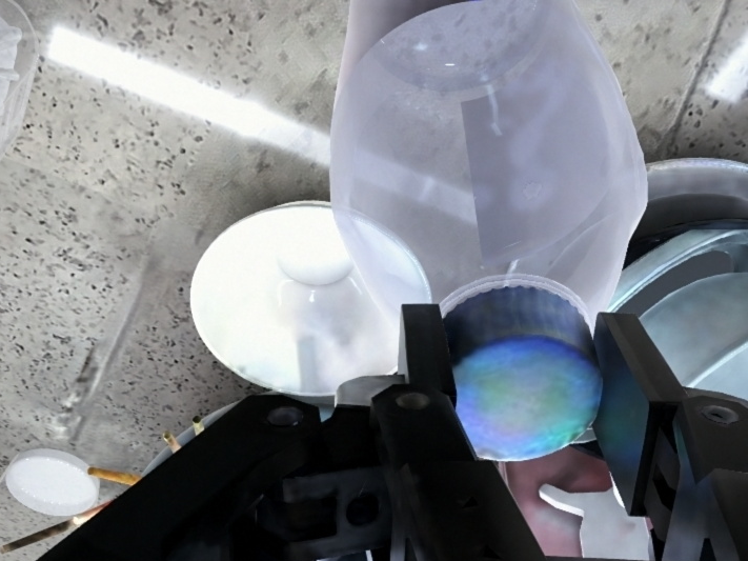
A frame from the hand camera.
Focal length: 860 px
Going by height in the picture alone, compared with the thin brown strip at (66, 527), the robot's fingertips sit higher.
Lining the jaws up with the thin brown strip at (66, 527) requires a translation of 181mm to the left and 200mm down.
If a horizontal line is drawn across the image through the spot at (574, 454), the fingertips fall above it.
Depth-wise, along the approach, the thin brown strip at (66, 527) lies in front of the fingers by 197mm.
